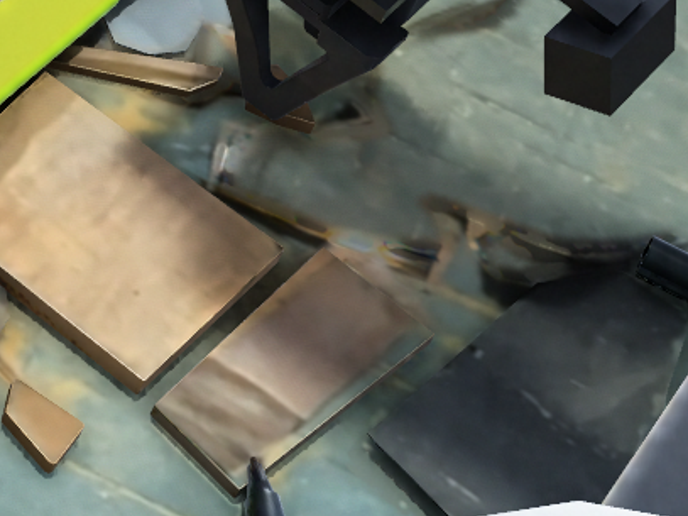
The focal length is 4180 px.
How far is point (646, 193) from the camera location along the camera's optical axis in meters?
1.450

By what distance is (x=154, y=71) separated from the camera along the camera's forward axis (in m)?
1.401

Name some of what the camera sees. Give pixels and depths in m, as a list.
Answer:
- tan wood offcut (81,193): 1.353 m
- small brown wood block (296,340): 1.349 m
- tiny wood chip (38,420): 1.294 m
- black pen cap (673,263): 1.416 m

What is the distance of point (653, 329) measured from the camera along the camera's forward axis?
140.8 centimetres

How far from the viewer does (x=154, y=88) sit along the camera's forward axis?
1400mm

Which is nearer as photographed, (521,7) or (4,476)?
(4,476)

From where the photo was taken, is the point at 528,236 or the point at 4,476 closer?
the point at 4,476

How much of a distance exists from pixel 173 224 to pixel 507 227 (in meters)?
0.126

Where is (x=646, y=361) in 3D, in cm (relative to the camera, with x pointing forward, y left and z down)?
(139.9, -10.1, 3.4)

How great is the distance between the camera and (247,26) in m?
1.357

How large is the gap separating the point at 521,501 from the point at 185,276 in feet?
0.426

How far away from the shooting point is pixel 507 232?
1417 millimetres

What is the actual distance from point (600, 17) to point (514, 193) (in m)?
0.140

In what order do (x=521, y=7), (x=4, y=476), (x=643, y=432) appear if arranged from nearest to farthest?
1. (x=4, y=476)
2. (x=643, y=432)
3. (x=521, y=7)

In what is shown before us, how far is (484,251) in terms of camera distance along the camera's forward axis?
1.408 m

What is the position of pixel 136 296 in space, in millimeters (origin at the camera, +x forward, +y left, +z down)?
(1334, 66, 12)

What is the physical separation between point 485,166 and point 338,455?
146 mm

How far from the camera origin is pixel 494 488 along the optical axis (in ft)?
4.397
